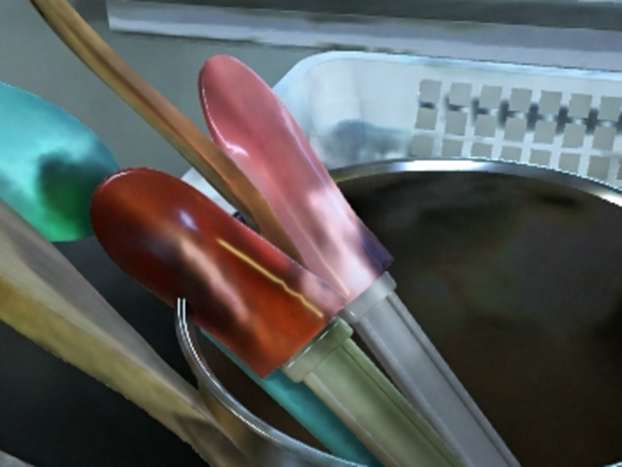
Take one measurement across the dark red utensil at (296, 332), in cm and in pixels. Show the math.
Physical span ~ 11.7 cm
Edge pixels: (97, 187), (440, 437)
Span in the image = sqrt((440 - 97)**2 + (437 - 187)**2) = 424 px
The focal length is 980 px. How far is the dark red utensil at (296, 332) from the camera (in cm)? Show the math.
Distance from the camera = focal length * physical span / span in the image = 980 * 11.7 / 424 = 27.0 cm
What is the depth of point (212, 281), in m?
0.252
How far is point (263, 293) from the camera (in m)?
0.255
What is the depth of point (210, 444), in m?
0.220
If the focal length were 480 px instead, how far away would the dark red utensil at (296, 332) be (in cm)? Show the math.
Distance from the camera = focal length * physical span / span in the image = 480 * 11.7 / 424 = 13.2 cm
